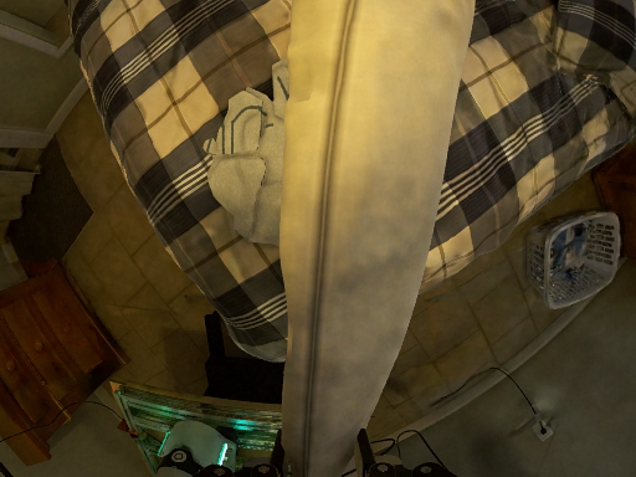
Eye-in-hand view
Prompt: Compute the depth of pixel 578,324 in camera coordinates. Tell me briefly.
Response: The z-distance from the camera to pixel 578,324 is 117.6 centimetres.

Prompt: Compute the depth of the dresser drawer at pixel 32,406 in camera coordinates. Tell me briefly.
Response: The z-distance from the camera to the dresser drawer at pixel 32,406 is 69.0 centimetres.

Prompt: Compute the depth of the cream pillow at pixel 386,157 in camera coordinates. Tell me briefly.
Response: The z-distance from the camera to the cream pillow at pixel 386,157 is 8.7 centimetres.

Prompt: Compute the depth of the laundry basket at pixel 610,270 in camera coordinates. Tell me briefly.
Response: The z-distance from the camera to the laundry basket at pixel 610,270 is 103.5 centimetres.

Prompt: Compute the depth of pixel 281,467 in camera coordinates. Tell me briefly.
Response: The z-distance from the camera to pixel 281,467 is 10.6 centimetres.

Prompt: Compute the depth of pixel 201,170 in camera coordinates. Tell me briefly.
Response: The z-distance from the camera to pixel 201,170 is 53.3 centimetres.

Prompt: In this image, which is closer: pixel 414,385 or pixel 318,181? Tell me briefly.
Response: Between pixel 318,181 and pixel 414,385, the nearer to the camera turns out to be pixel 318,181.

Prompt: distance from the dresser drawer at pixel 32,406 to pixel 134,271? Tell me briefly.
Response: The distance from the dresser drawer at pixel 32,406 to pixel 134,271 is 87.8 centimetres.

